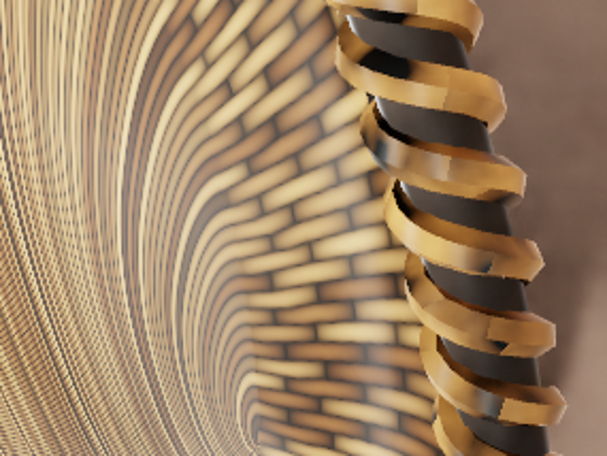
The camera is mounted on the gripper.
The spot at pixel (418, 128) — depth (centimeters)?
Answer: about 7.5 centimetres
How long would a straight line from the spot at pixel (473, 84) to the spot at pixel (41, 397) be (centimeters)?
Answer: about 14.5 centimetres
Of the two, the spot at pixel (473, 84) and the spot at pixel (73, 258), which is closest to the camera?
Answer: the spot at pixel (473, 84)
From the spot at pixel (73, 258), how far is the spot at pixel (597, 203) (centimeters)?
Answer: about 8.5 centimetres
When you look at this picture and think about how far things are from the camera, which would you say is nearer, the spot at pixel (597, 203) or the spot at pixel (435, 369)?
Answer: the spot at pixel (435, 369)
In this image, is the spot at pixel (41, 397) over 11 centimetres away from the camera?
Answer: yes
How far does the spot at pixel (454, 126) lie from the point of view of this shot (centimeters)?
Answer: about 7.5 centimetres
